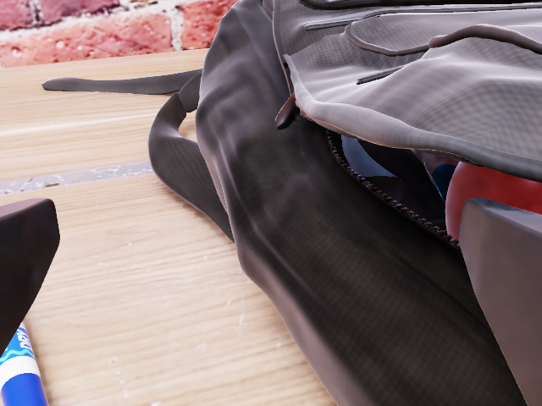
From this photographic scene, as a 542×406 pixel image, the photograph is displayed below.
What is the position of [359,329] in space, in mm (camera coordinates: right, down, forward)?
(29, 42, 184)

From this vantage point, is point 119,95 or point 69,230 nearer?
point 69,230

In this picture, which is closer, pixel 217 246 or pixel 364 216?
pixel 364 216

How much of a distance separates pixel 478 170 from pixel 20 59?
0.588 m

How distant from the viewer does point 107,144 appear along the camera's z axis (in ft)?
1.590

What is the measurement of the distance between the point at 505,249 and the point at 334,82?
0.152 metres

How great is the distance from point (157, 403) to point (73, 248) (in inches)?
5.52

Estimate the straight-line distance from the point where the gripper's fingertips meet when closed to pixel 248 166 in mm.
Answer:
128

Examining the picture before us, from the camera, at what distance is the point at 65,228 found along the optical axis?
0.385 meters

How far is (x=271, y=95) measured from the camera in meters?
0.289

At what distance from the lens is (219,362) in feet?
0.942

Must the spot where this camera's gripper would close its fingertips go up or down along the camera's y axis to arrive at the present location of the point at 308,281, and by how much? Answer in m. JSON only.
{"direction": "down", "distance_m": 0.024}

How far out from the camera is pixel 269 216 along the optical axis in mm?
231

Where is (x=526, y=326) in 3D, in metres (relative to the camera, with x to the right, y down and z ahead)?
(0.042, 0.020, 0.090)

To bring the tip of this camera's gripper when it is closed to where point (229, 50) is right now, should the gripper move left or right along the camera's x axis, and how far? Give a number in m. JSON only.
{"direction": "left", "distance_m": 0.024}

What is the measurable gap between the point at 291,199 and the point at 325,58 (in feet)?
0.303

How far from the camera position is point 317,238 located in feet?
0.669

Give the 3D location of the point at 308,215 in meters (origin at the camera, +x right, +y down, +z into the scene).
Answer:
(0.014, 0.005, 0.213)

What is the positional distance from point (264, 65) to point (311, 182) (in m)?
0.112

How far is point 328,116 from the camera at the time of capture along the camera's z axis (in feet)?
0.541

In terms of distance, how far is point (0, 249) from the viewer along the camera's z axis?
0.099m

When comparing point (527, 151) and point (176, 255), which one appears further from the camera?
point (176, 255)

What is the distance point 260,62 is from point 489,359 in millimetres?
215

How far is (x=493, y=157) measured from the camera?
97 mm

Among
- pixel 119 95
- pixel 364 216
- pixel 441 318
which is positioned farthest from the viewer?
pixel 119 95

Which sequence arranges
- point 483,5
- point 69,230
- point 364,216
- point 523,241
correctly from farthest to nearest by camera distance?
point 69,230 > point 483,5 > point 364,216 > point 523,241

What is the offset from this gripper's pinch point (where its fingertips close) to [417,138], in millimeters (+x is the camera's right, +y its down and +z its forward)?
(31, -17, -12)
